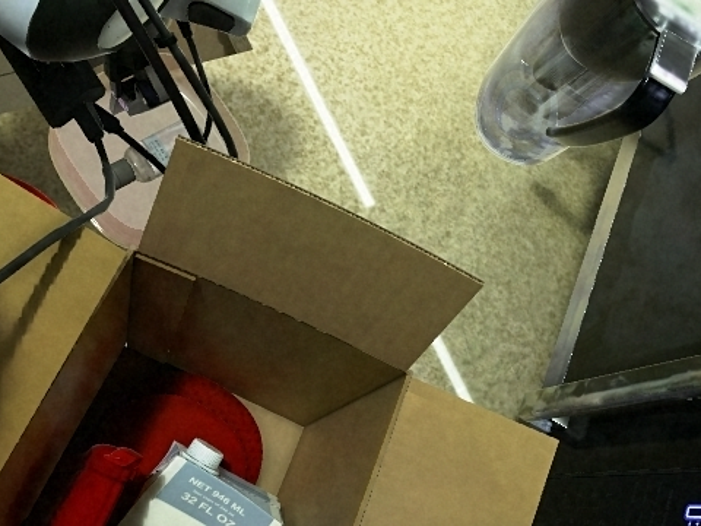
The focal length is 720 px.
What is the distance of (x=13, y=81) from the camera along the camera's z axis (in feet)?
4.887

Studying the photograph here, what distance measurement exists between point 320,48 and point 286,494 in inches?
17.70

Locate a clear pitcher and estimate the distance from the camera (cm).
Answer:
[544, 108], 68.3 cm

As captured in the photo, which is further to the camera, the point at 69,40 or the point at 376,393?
the point at 376,393

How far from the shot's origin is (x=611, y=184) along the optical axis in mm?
795

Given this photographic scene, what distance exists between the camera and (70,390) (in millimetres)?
415

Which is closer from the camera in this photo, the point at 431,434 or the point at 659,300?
the point at 431,434

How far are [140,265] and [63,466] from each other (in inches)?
7.48

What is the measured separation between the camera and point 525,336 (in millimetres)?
733

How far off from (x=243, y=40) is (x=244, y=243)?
43.8 centimetres

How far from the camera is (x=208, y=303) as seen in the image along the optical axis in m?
0.419

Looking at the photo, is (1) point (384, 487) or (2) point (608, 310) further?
(2) point (608, 310)

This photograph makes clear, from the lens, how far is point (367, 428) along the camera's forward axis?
1.402 feet

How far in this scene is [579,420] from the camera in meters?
0.614

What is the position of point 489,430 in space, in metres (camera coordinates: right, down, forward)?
(0.075, 0.090, 0.392)

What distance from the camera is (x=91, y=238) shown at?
1.189 feet

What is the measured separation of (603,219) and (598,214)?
49 mm

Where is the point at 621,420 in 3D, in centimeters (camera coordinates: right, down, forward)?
(20.7, 12.0, 56.5)
